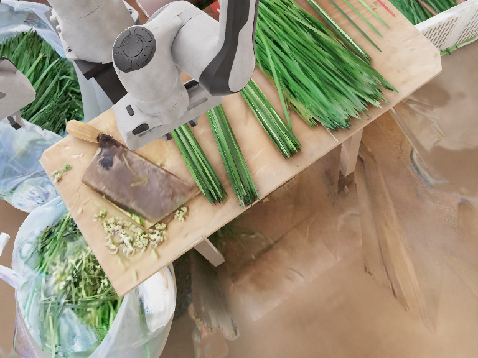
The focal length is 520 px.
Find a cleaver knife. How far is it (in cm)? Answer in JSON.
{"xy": [153, 201], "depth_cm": 102.8}
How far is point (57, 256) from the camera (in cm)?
126.1
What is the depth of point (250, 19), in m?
0.745
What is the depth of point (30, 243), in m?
1.287
